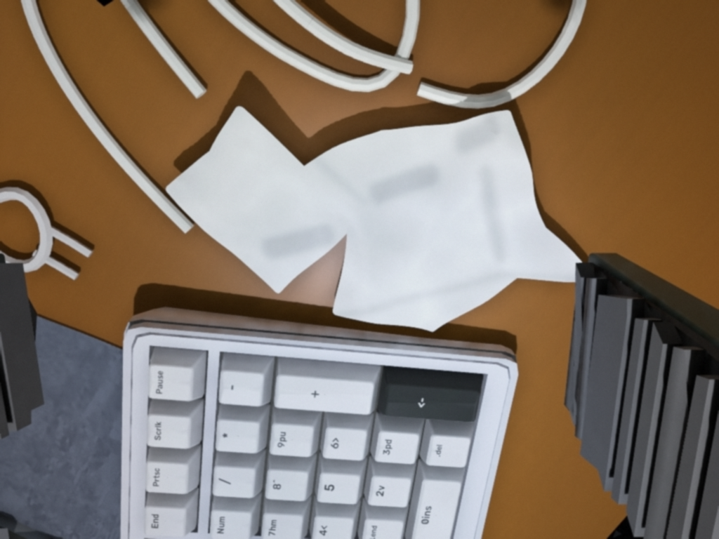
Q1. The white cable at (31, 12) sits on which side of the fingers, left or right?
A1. Left, as far as I can tell.

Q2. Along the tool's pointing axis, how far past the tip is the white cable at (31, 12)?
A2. Close to 138 millimeters.

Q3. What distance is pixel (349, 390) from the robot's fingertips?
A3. The gap is 133 millimeters.

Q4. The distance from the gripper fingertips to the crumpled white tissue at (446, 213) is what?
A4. Distance is 146 millimeters.

